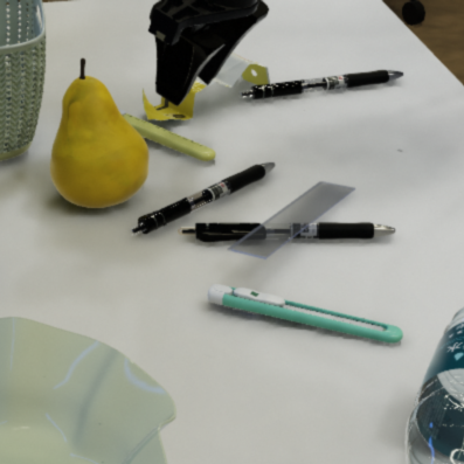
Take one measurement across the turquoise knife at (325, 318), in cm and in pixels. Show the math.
Actual span ≈ 12.6 cm
Endpoints: (208, 291), (403, 337)
Apparent span = √((403 − 208)² + (337 − 291)²) = 200 px
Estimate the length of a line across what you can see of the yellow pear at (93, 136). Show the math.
Actual span ≈ 6.3 cm
Endpoints: (50, 168), (122, 116)
Apparent span = √((122 − 50)² + (168 − 116)²) = 89 px
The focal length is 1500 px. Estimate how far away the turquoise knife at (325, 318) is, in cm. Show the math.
Depth = focal length × actual span ÷ apparent span = 1500 × 12.6 ÷ 200 = 94.5 cm
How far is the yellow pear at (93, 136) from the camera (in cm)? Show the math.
Depth = focal length × actual span ÷ apparent span = 1500 × 6.3 ÷ 89 = 106.2 cm
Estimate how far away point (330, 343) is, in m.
0.919
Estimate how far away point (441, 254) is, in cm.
102.1
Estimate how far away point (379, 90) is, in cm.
126.4
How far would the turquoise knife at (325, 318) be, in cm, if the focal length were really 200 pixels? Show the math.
Depth = focal length × actual span ÷ apparent span = 200 × 12.6 ÷ 200 = 12.6 cm
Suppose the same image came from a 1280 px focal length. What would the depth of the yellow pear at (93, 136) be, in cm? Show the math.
Depth = focal length × actual span ÷ apparent span = 1280 × 6.3 ÷ 89 = 90.6 cm
